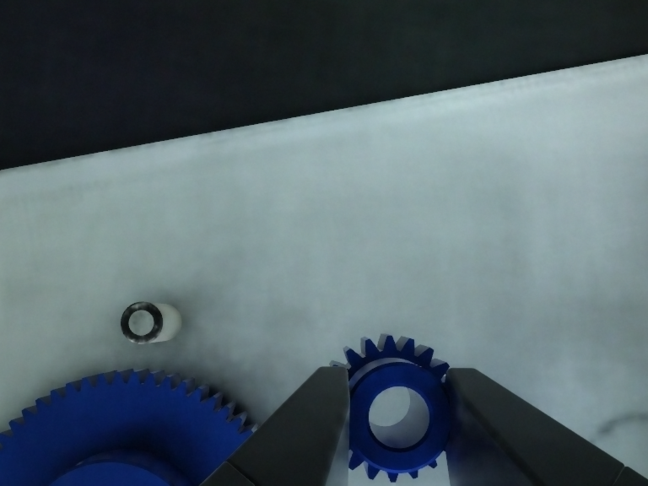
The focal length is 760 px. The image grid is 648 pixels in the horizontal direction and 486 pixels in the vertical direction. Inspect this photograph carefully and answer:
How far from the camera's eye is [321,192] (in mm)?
158

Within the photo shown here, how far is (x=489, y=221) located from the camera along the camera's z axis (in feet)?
0.516

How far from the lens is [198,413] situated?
0.144 metres

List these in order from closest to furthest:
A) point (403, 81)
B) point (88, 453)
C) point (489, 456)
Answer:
point (489, 456) < point (88, 453) < point (403, 81)

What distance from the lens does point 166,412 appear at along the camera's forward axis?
144 millimetres

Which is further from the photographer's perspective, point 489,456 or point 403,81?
point 403,81

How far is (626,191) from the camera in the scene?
158mm

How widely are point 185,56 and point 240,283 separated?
5.3cm

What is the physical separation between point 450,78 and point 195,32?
5.8 centimetres

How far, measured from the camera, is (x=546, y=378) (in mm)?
154

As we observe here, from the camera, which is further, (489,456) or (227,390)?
(227,390)

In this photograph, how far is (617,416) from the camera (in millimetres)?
153

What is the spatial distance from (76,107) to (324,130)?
0.055 meters

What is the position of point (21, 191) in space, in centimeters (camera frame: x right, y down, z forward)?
(-6.3, -1.1, 15.9)

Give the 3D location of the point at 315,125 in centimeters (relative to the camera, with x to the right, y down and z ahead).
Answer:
(-0.2, -2.5, 16.0)

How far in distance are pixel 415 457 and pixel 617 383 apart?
0.069 m

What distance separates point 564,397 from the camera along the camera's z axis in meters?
0.154
